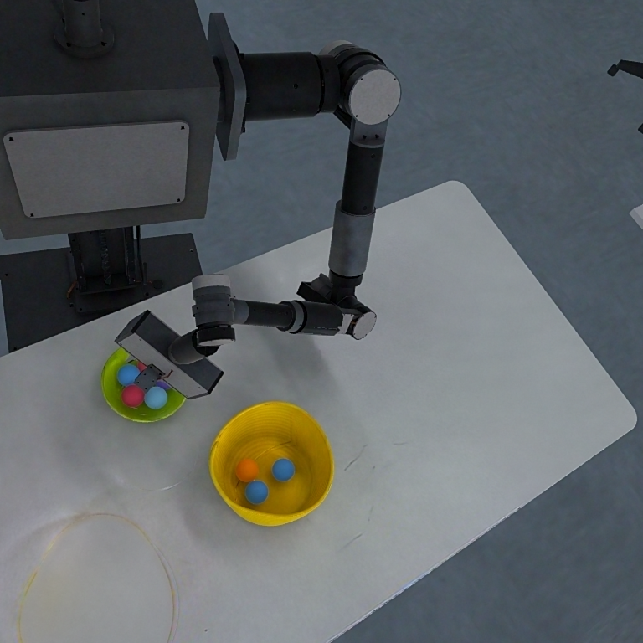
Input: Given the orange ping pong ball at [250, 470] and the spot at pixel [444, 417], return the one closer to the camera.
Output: the orange ping pong ball at [250, 470]
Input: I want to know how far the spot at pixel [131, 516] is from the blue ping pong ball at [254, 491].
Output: 8 in
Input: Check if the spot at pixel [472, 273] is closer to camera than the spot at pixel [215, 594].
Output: no
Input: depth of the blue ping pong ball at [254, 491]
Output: 44 in
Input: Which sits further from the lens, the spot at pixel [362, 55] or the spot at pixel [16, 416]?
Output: the spot at pixel [16, 416]
